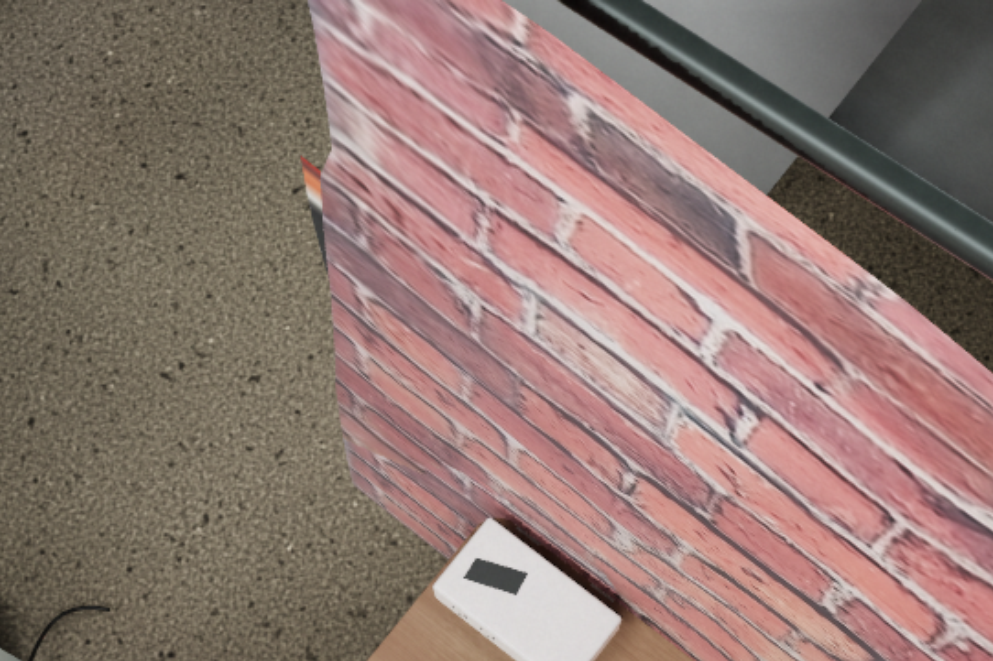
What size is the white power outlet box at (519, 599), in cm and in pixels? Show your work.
Actual size ≈ 14.0 cm
Opposite edges: (459, 553), (595, 658)
Size in the image = √((595 − 459)² + (658 − 553)²) = 172 px
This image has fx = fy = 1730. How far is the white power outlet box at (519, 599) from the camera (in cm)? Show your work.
Distance from the camera = focal length × actual size / size in the image = 1730 × 14.0 / 172 = 140.8 cm
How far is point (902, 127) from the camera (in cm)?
238.2
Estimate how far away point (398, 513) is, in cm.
177.7
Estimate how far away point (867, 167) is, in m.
0.72
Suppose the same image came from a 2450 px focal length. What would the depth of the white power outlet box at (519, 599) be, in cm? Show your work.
Distance from the camera = focal length × actual size / size in the image = 2450 × 14.0 / 172 = 199.4 cm
